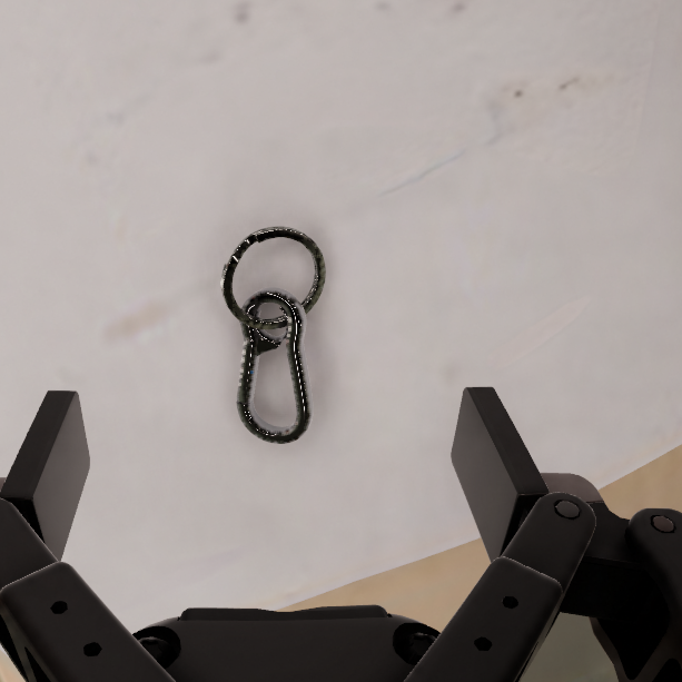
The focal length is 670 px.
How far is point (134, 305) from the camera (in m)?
0.19
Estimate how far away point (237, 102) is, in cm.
16.6
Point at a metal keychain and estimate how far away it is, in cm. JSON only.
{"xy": [312, 248], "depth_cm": 17.7}
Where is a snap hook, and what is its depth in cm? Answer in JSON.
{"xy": [296, 352], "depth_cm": 18.3}
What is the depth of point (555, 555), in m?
0.09
